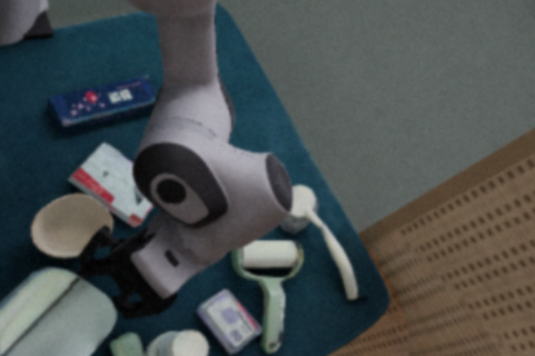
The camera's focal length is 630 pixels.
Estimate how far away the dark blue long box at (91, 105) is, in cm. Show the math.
Actual span ≈ 17.6 cm
Endpoints: (52, 116), (155, 90)
Span in pixels = √((155 − 52)² + (116 − 90)²) = 106 px
Distance = focal length × actual span ÷ span in pixels = 630 × 17.6 ÷ 106 = 104.6 cm
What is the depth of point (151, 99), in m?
1.06
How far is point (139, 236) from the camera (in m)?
0.78
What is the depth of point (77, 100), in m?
1.01
